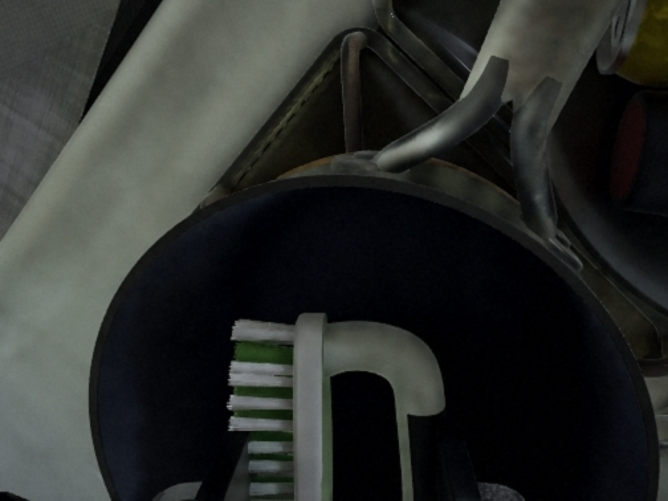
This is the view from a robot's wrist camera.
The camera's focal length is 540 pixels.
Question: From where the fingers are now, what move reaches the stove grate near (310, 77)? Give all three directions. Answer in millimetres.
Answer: left 21, then up 118, then forward 111

